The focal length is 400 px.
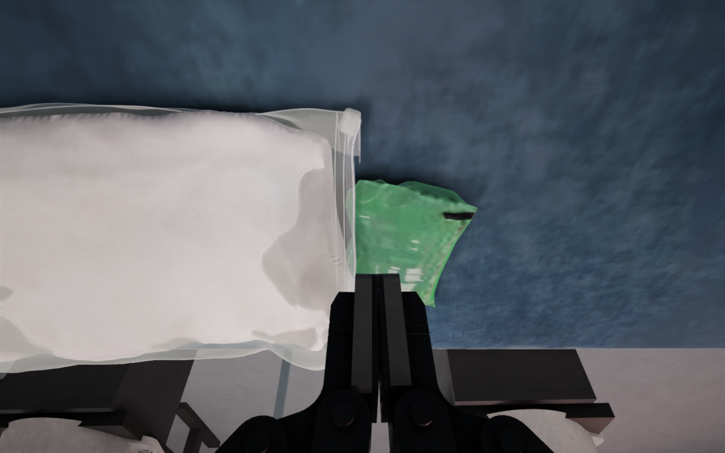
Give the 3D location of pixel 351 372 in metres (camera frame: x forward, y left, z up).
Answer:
(0.101, 0.003, -0.037)

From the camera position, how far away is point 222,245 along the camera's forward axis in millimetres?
191

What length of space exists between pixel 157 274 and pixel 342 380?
151 mm

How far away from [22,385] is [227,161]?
466 mm

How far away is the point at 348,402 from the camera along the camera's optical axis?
0.09 m

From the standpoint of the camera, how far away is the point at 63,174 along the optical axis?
0.536 feet

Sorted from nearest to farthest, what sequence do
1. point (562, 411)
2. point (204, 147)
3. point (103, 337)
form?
point (204, 147) → point (103, 337) → point (562, 411)

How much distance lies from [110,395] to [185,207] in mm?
366

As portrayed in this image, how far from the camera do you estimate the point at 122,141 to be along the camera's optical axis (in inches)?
6.42

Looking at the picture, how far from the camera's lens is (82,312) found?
0.23 meters

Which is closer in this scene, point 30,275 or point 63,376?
point 30,275

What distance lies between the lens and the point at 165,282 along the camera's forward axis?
0.700 ft

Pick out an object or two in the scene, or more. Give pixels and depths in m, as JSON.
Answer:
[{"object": "white plastic bag", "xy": [316, 276], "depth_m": 0.201}]

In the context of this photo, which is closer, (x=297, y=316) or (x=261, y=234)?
(x=261, y=234)

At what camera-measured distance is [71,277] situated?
0.21 metres

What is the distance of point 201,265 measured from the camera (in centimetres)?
20.4

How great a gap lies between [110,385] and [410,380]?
46.5 centimetres

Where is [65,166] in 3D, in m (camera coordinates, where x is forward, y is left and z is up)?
(0.163, 0.122, 0.025)
